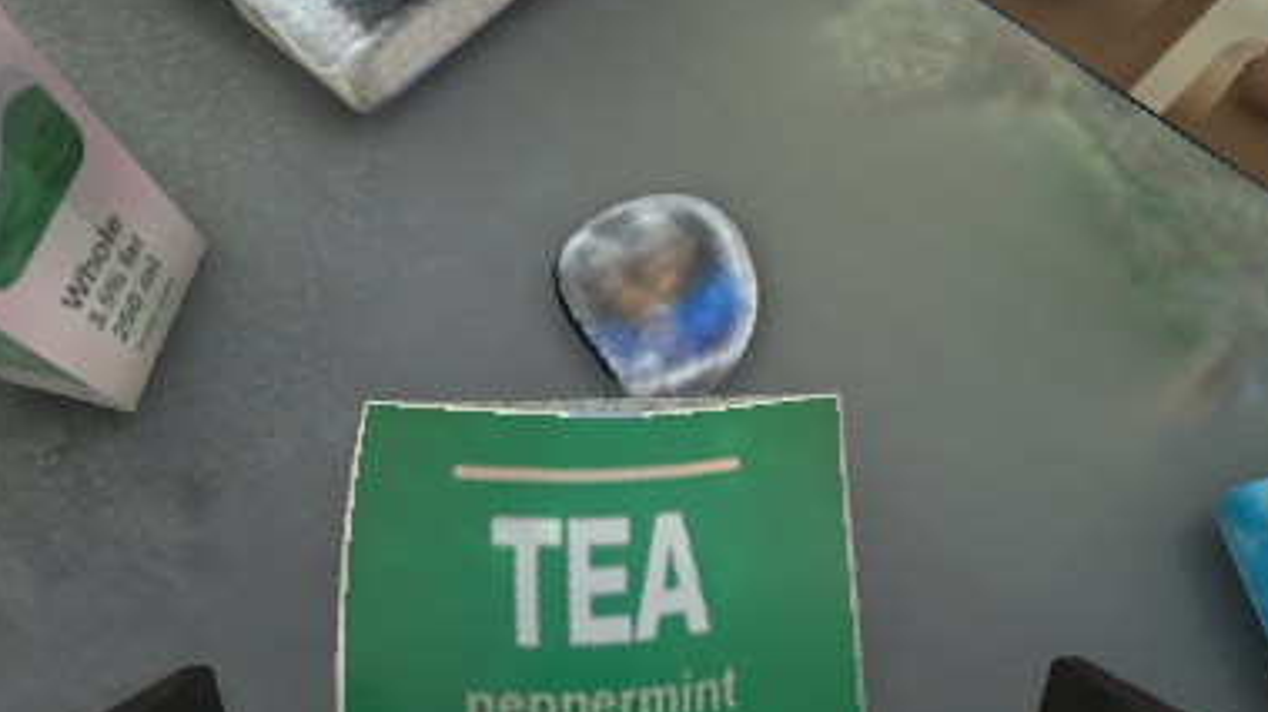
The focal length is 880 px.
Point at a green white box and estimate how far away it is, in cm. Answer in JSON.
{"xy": [553, 620], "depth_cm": 13.9}
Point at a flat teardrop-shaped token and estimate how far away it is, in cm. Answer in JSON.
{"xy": [647, 279], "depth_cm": 24.5}
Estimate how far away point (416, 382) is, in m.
0.235
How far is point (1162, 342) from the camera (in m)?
0.240
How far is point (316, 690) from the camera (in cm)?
20.6
